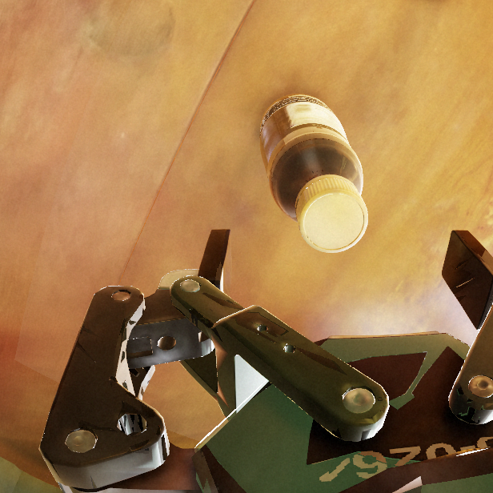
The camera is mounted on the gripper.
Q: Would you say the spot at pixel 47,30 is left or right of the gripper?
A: Left, I think.
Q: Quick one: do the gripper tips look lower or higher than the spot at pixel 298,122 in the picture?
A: In the picture, the gripper tips appear lower than the spot at pixel 298,122.
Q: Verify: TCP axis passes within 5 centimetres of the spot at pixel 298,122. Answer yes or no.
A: Yes
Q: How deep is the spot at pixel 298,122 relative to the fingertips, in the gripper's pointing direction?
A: That'd be 11.3 centimetres.
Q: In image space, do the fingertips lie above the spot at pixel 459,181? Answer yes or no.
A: No.
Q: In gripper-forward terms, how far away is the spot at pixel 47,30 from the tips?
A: 22.9 centimetres along the approach axis.
